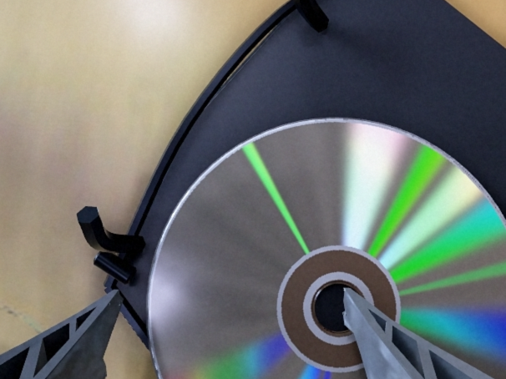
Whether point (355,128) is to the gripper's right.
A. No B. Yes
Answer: B
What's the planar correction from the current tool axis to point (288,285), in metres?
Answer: 0.017 metres right, 0.002 metres up
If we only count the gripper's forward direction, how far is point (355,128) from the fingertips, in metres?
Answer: 0.027 metres
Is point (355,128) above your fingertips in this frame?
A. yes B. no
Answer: A
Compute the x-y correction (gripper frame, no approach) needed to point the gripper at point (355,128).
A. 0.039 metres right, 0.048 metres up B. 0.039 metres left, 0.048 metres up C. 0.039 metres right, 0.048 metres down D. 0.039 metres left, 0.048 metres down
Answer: A
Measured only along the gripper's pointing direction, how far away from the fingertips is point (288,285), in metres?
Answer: 0.010 metres
